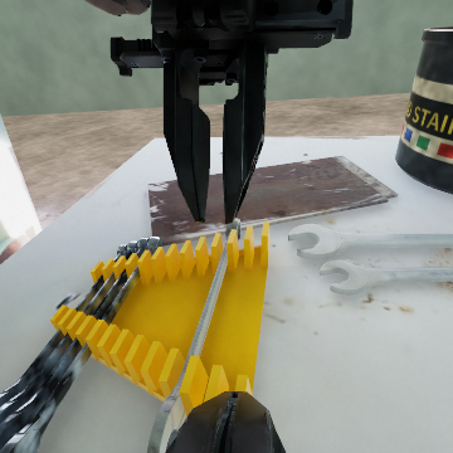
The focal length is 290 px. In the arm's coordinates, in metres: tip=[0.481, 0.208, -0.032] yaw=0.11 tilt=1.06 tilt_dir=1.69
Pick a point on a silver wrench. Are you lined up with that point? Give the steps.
Silver wrench: at (27, 439)
Spot straight below the gripper: (238, 418)
Error right in the image ≈ -0.072 m
Error up in the image ≈ -0.001 m
Image right, in the arm's axes = (cos(yaw), sin(yaw)) = (cos(0.11), sin(0.11)) = (0.994, 0.110)
Image up, in the arm's axes = (-sin(yaw), cos(yaw)) = (-0.110, 0.994)
Move = error right × image right + error up × image up = -0.072 × (0.994, 0.110) + (-0.001) × (-0.110, 0.994) = (-0.071, -0.009) m
Goal = tip + move = (0.481, 0.208) + (-0.071, -0.009) = (0.410, 0.199) m
Length of the move = √((-0.071)² + (-0.009)²) = 0.072 m
Lined up (within 0.02 m)? 0.072 ≥ 0.02, so no
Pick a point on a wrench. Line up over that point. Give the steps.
Wrench: at (317, 232)
Spot straight below the gripper: (238, 418)
Error right in the image ≈ 0.049 m
Error up in the image ≈ 0.124 m
Image right, in the arm's axes = (cos(yaw), sin(yaw)) = (cos(0.11), sin(0.11)) = (0.994, 0.110)
Image up, in the arm's axes = (-sin(yaw), cos(yaw)) = (-0.110, 0.994)
Move = error right × image right + error up × image up = 0.049 × (0.994, 0.110) + 0.124 × (-0.110, 0.994) = (0.035, 0.129) m
Goal = tip + move = (0.481, 0.208) + (0.035, 0.129) = (0.516, 0.337) m
Length of the move = √(0.035² + 0.129²) = 0.134 m
Lined up before the move (within 0.02 m)? 0.134 ≥ 0.02, so no
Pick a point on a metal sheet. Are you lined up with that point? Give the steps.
Metal sheet: at (390, 193)
Spot straight below the gripper: (238, 418)
Error right in the image ≈ 0.124 m
Error up in the image ≈ 0.186 m
Image right, in the arm's axes = (cos(yaw), sin(yaw)) = (cos(0.11), sin(0.11)) = (0.994, 0.110)
Image up, in the arm's axes = (-sin(yaw), cos(yaw)) = (-0.110, 0.994)
Move = error right × image right + error up × image up = 0.124 × (0.994, 0.110) + 0.186 × (-0.110, 0.994) = (0.103, 0.199) m
Goal = tip + move = (0.481, 0.208) + (0.103, 0.199) = (0.584, 0.407) m
Length of the move = √(0.103² + 0.199²) = 0.224 m
Lined up (within 0.02 m)? 0.224 ≥ 0.02, so no
